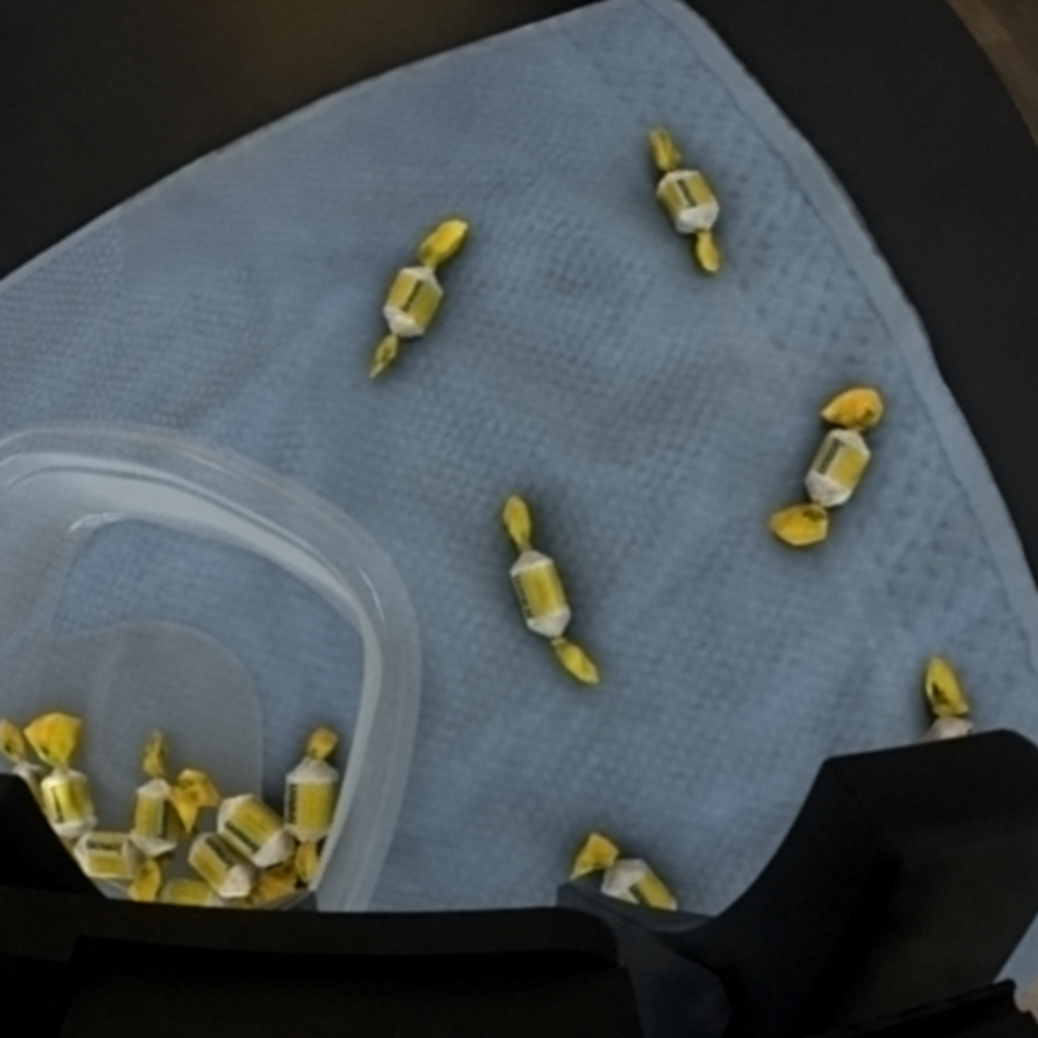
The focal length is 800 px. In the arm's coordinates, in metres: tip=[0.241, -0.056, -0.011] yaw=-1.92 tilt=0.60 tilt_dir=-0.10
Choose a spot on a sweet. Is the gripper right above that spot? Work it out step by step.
Sweet: pixel (240, 817)
Going straight down, the gripper lands at: (485, 826)
Offset right in the image ≈ -0.074 m
Offset up in the image ≈ 0.004 m
Image right, in the arm's axes = (cos(yaw), sin(yaw)) = (cos(-1.92), sin(-1.92)) = (-0.342, -0.940)
Image up, in the arm's axes = (-sin(yaw), cos(yaw)) = (0.940, -0.342)
Move = offset right * image right + offset up * image up = -0.074 * (-0.342, -0.940) + 0.004 * (0.940, -0.342) = (0.029, 0.068) m
Goal = tip + move = (0.241, -0.056) + (0.029, 0.068) = (0.270, 0.012) m
Distance to move = sqrt(0.029^2 + 0.068^2) = 0.074 m
Lined up (within 0.02 m)? 0.074 >= 0.02, so no
